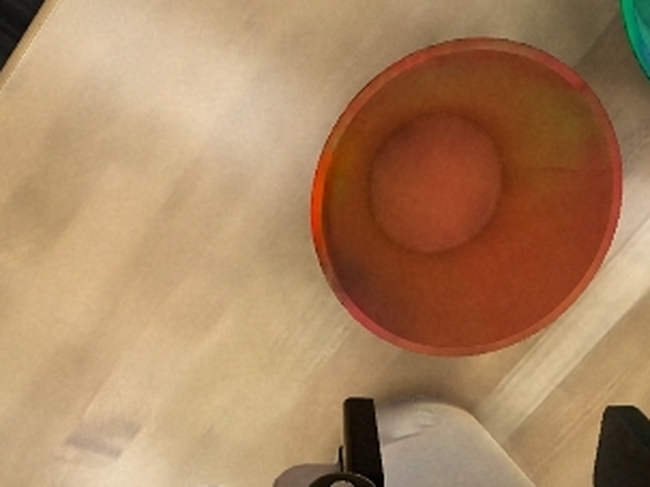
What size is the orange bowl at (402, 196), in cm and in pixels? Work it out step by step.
Physical size ≈ 12.0 cm
Edges: (466, 38), (466, 355)
Size in pixels = 355 - 38 = 317 px
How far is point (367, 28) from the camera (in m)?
0.303
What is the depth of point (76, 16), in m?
0.288
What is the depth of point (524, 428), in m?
0.386
